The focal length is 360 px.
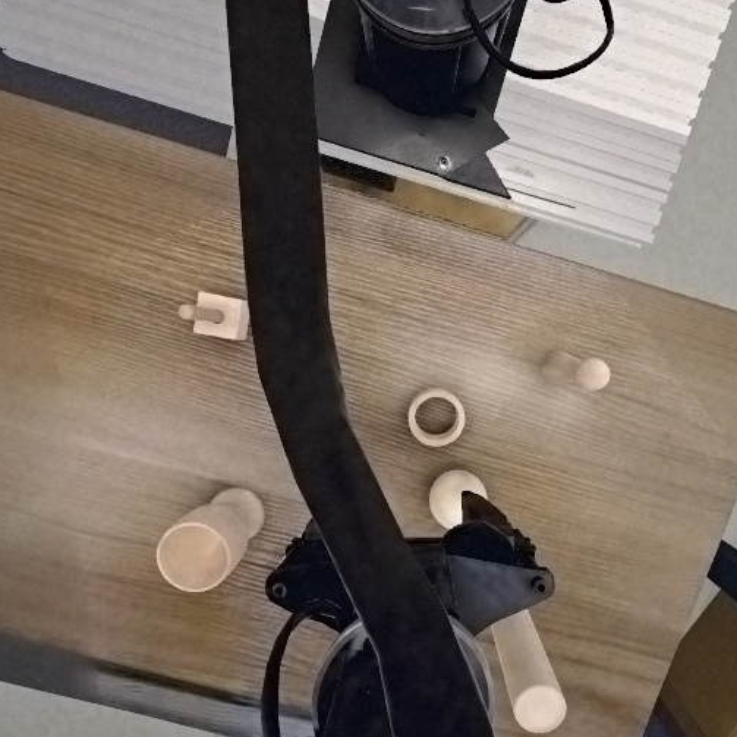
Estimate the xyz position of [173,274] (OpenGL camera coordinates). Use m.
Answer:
(-0.134, 0.067, -0.285)

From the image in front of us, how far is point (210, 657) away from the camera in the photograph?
30.9 centimetres

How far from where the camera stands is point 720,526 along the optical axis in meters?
0.240

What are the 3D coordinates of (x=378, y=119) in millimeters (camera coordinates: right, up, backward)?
(13, 175, -255)

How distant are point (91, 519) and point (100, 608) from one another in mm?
74

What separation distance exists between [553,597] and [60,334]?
16.76 inches

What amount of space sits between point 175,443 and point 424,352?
7.92 inches

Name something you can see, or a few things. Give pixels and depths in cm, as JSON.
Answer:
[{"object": "wooden ring", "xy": [438, 441], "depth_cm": 25.1}, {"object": "wooden egg cup", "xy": [213, 526], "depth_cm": 23.7}, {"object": "tall wooden cylinder", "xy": [547, 698], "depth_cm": 18.0}]

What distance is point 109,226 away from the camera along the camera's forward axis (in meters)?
0.288

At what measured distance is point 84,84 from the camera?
3.400 feet

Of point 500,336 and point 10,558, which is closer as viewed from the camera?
point 500,336

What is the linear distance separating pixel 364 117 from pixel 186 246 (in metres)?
0.156

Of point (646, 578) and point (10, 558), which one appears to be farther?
point (10, 558)

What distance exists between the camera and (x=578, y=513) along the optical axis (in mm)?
255

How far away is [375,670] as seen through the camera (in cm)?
7.4

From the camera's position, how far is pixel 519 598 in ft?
0.384

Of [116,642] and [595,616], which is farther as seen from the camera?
[116,642]

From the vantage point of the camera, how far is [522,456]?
10.16 inches
